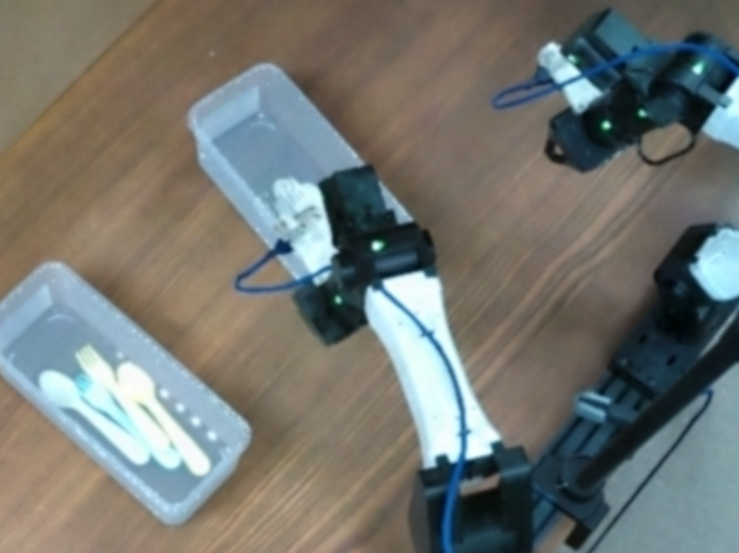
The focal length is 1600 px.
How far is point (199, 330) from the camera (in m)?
1.889
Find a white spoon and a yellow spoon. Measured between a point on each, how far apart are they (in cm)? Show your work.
White spoon: pixel (64, 397), depth ≈ 184.9 cm
Yellow spoon: pixel (128, 377), depth ≈ 185.6 cm
Offset across the image ≈ 7.7 cm
Depth offset = 185.6 − 184.9 = 0.7 cm
Distance = √(offset across the image² + depth offset²) = √(7.7² + 0.7²) = 7.7 cm
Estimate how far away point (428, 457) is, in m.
1.322
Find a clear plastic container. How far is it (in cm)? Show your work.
Location: (272, 135)
Edge pixels: (219, 189), (312, 107)
Span in the image = √((312 − 219)² + (189 − 107)²) = 124 px
True span ≈ 15.1 cm
Distance from the camera = focal length × true span / span in the image = 1600 × 15.1 / 124 = 194.8 cm
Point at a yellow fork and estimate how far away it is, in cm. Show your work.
Location: (159, 439)
Edge pixels: (80, 350), (165, 450)
Span in the image = √((165 − 80)² + (450 − 350)²) = 131 px
True span ≈ 15.9 cm
Distance from the camera = focal length × true span / span in the image = 1600 × 15.9 / 131 = 194.2 cm
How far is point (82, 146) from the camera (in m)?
1.991
